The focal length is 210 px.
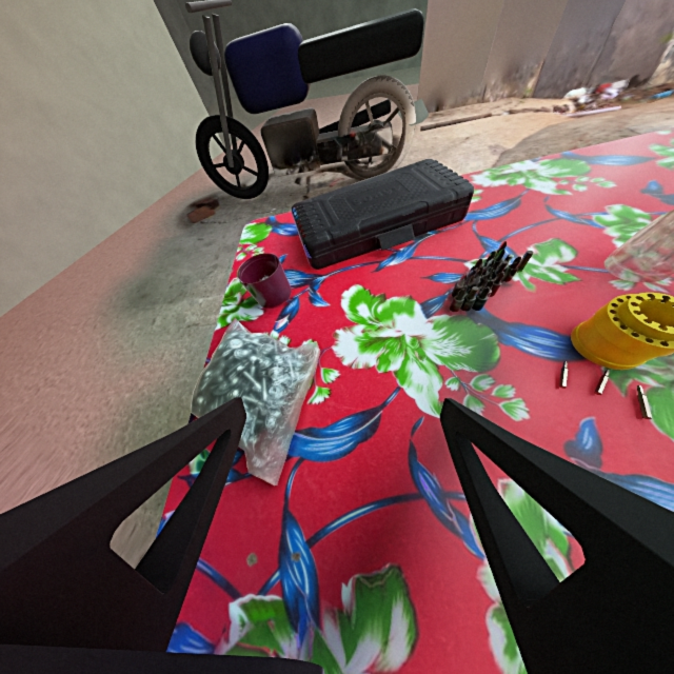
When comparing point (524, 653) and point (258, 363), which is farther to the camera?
point (258, 363)

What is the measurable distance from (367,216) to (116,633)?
348 mm

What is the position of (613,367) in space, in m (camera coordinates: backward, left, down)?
(-0.181, -0.236, 0.026)

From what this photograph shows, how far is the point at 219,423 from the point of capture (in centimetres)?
8.7

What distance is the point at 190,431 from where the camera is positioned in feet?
0.24

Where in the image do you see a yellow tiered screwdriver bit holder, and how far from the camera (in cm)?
(621, 343), 16.4 cm

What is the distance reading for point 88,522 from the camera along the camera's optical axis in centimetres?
4.5

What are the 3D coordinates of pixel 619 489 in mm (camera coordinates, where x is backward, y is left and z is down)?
(-48, -64, 34)

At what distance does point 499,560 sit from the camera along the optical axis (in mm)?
69

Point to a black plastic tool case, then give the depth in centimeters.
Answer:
(413, 200), 29.0 centimeters

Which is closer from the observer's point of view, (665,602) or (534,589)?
(665,602)

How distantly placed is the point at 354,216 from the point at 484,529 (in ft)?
1.06

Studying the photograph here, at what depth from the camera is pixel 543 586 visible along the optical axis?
6.4cm

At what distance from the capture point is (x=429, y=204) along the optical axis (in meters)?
0.28

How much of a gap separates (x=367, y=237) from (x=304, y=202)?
5.05 inches

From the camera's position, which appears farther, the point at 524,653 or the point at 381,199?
the point at 381,199

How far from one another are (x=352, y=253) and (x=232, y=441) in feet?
0.92

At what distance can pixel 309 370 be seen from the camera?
0.711 ft

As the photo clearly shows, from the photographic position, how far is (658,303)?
0.531 ft
